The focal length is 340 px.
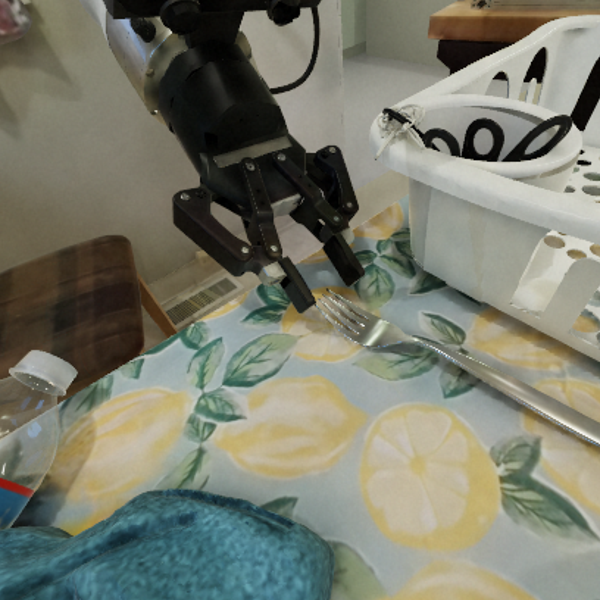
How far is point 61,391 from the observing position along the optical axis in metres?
0.217

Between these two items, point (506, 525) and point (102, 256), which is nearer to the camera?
point (506, 525)

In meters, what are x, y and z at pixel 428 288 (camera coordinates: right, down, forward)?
(0.107, -0.008, 0.273)

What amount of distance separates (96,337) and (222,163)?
1.993ft

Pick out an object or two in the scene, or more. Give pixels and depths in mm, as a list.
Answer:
- white dish rack [506, 258]: 209 mm
- fork [512, 388]: 188 mm

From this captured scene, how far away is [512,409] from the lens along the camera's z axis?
0.634 feet

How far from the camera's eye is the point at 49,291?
32.21 inches

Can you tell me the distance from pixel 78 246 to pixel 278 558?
40.03 inches

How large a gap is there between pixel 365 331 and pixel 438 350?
5.6 cm

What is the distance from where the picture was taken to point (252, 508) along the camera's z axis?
162 mm

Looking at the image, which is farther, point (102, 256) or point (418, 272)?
point (102, 256)

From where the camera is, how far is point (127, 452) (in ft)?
0.686

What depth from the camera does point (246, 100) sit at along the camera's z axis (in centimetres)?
22.8

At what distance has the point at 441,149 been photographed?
277mm

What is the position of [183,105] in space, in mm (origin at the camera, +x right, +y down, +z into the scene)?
(-73, -122, 232)

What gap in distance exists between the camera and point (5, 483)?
16.7 cm

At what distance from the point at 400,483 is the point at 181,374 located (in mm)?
164
